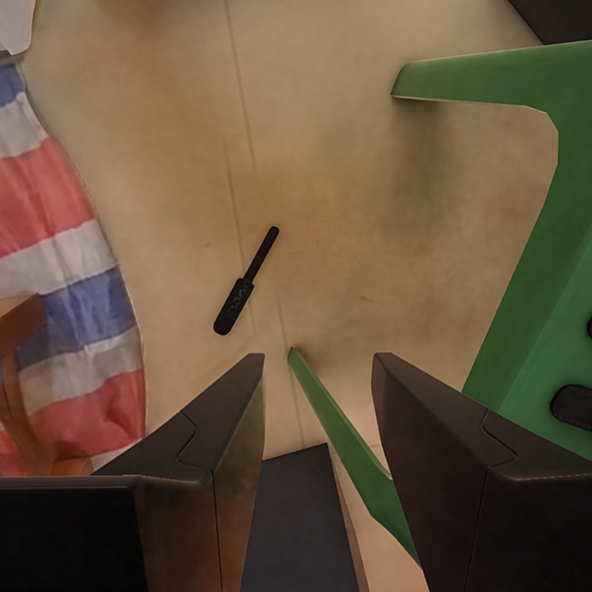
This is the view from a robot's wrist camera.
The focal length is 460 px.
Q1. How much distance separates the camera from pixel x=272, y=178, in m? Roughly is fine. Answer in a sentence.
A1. The depth of pixel x=272, y=178 is 0.44 m.

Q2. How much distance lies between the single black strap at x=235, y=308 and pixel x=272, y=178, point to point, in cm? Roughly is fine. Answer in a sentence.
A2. A string stretched from the single black strap at x=235, y=308 to pixel x=272, y=178 would measure 14 cm.

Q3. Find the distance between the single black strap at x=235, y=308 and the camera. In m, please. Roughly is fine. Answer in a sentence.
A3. Looking through the camera, the single black strap at x=235, y=308 is about 0.47 m away.

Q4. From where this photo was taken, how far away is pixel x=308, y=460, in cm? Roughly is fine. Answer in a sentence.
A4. The z-distance from the camera to pixel x=308, y=460 is 51 cm.

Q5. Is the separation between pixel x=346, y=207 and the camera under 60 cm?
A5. yep

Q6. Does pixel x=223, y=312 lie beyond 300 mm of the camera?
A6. yep

